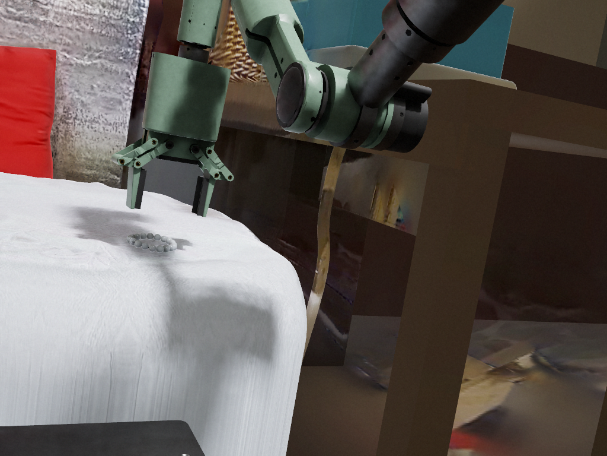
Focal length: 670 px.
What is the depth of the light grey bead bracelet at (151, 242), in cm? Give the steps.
Real size ≈ 6.5 cm
Endpoints: (126, 238), (177, 246)
Size in the image = √((177 − 126)² + (246 − 238)²) = 52 px
Distance from the camera = focal length × real size ÷ size in the image = 670 × 6.5 ÷ 52 = 83.8 cm
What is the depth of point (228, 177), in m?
0.875
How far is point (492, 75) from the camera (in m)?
1.152
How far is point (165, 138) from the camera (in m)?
0.825
